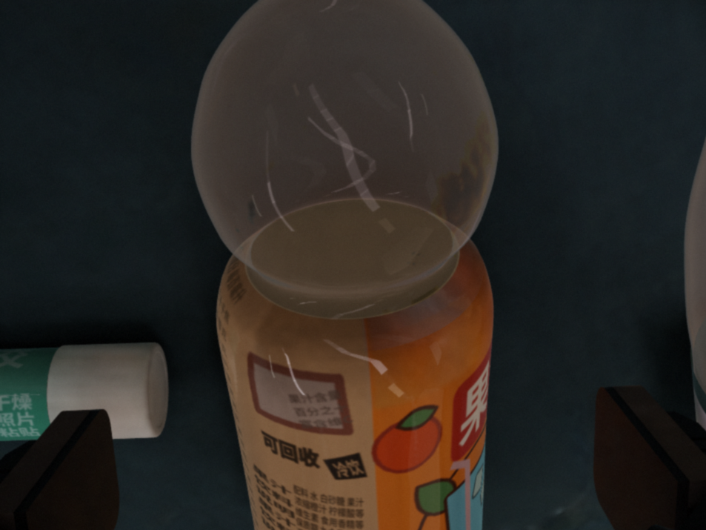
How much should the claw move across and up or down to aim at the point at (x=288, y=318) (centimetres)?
left by 1.3, then up by 1.8
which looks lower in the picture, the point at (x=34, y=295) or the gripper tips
the gripper tips
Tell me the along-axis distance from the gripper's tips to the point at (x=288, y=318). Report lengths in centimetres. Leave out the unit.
1.3
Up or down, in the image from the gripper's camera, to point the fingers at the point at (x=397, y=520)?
down
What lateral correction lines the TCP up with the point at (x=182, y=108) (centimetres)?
left by 3.9
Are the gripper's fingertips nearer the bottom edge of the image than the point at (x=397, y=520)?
no
